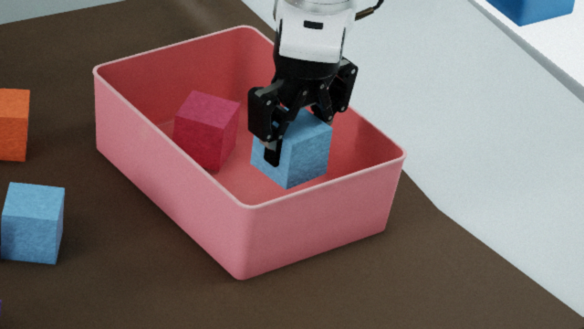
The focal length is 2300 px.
The red block at 212,141 lies at roughly 2.71 m from the camera.
The 3D distance between the blue block at 37,220 and the red block at 212,141 comes to 0.28 m.
The camera is separated from the blue block at 37,220 by 2.52 m.
The point at 191,301 lies at a distance from the point at 119,169 of about 0.26 m.
The camera's distance to the point at 136,111 comes out to 2.63 m.
The point at 20,228 appears at a camera distance of 2.52 m.
The camera's distance to the point at 163,123 comes out to 2.80 m.
The distance from the point at 450,262 to the point at 157,262 is 0.34 m.
